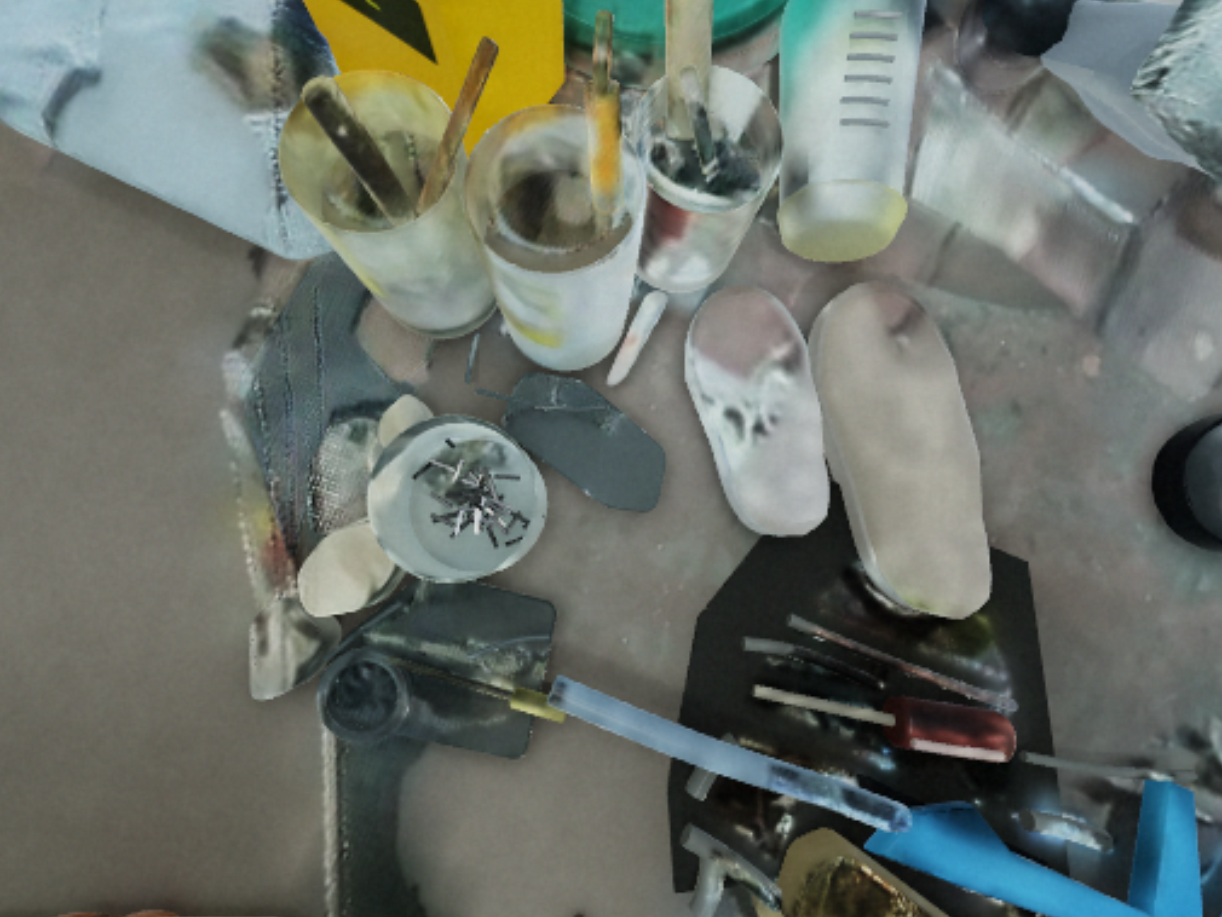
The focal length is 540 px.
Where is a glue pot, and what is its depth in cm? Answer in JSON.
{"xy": [388, 226], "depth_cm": 25.4}
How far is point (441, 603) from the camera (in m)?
0.313
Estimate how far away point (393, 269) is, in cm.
24.8
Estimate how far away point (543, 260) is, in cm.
24.6
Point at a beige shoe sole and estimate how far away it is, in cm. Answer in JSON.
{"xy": [882, 364], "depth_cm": 31.3}
